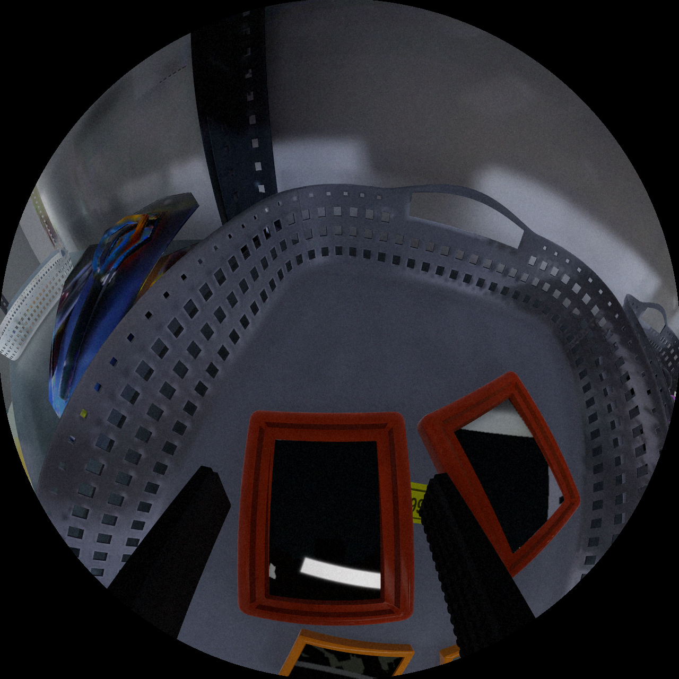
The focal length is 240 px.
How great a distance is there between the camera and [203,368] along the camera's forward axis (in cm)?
10.6

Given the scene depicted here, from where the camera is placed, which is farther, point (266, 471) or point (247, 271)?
point (247, 271)

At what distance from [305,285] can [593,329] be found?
23.5 centimetres

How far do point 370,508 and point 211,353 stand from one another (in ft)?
0.350

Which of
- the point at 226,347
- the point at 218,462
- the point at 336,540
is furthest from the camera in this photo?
the point at 226,347

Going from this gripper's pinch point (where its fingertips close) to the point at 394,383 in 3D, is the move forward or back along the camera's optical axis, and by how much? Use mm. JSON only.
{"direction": "forward", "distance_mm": 49}

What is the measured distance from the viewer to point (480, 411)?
0.340ft

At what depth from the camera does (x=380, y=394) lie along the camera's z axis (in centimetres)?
12.4

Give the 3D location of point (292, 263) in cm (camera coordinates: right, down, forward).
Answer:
(-3.6, -5.8, 17.0)

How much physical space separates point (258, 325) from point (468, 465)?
0.143 metres

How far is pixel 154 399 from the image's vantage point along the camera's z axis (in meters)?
0.079

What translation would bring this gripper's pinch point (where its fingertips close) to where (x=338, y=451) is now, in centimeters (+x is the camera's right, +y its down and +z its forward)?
(0.6, -0.4, 1.6)

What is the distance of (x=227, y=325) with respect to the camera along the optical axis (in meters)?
0.120

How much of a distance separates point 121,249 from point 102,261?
70 mm

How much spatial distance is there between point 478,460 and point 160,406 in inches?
5.96

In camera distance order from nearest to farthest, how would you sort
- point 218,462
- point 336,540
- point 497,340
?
point 336,540, point 218,462, point 497,340

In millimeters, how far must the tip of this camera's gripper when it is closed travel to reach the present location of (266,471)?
27

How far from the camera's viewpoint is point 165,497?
0.249ft

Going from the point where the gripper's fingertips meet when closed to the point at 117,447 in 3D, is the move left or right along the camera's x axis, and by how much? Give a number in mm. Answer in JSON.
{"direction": "left", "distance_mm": 84}

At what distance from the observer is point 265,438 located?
97mm

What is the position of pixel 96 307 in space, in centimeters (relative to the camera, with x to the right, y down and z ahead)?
(-21.0, -2.7, 12.4)

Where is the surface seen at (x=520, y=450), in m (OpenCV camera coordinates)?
(0.097, 0.059, 0.089)

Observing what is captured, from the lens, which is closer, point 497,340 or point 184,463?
point 184,463

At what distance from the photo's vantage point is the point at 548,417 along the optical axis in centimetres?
10.7

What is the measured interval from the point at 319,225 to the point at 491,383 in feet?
0.523

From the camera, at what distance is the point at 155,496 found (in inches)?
2.80

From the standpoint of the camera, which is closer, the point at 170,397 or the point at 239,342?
the point at 170,397
